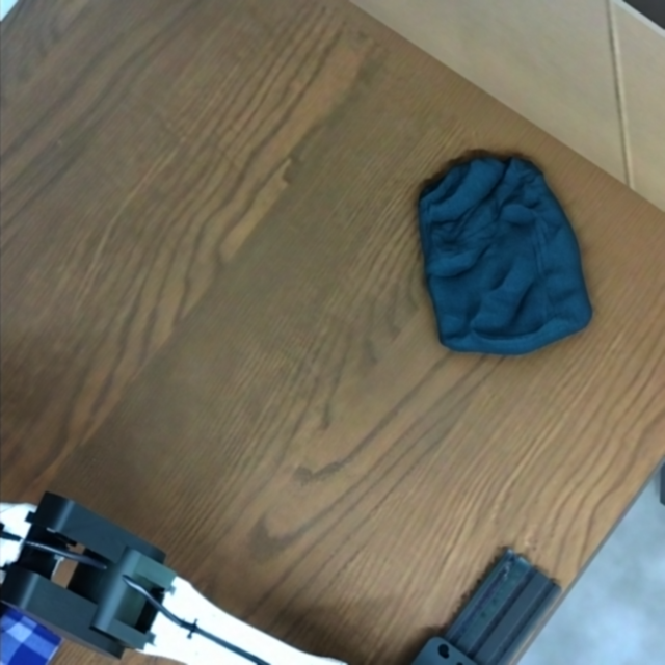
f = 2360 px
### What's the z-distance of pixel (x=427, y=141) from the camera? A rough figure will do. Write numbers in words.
Two hundred twenty-nine centimetres

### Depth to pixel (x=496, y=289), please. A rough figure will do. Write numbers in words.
Two hundred twenty centimetres

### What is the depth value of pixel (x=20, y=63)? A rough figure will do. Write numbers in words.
Two hundred thirty-seven centimetres

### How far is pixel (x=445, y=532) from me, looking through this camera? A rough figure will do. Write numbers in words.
Two hundred seventeen centimetres

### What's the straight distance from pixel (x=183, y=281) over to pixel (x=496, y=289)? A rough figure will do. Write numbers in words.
Thirty-one centimetres

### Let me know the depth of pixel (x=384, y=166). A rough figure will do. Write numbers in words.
Two hundred twenty-nine centimetres

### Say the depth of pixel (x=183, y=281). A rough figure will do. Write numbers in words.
Two hundred twenty-eight centimetres

